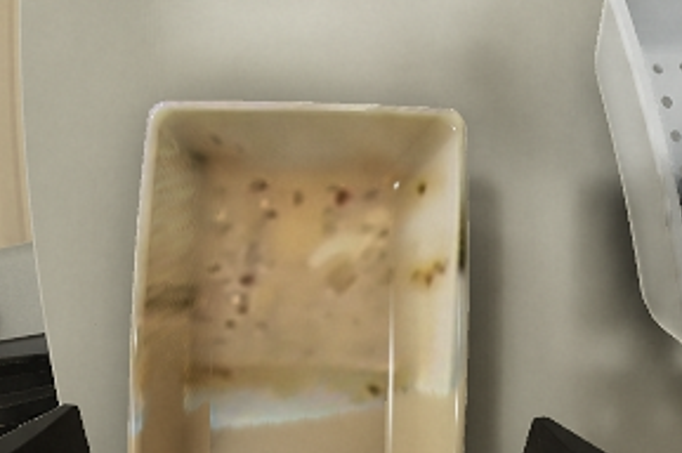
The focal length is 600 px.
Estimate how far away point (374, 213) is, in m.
0.165
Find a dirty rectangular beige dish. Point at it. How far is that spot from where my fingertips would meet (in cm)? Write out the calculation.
Where the fingertips would meet: pixel (303, 443), depth ≈ 11.0 cm
Dirty rectangular beige dish: pixel (348, 314), depth ≈ 16.1 cm
Ahead = object depth - fingertip depth = 16.1 - 11.0 = 5.1 cm
Right of the fingertips ≈ 1.1 cm
Down from the fingertips ≈ -1.7 cm
Distance = sqrt(ahead^2 + right^2 + down^2) = sqrt(5.1^2 + 1.1^2 + (-1.7)^2) = 5.5 cm
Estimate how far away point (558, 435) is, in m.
0.096
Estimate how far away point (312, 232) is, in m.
0.164
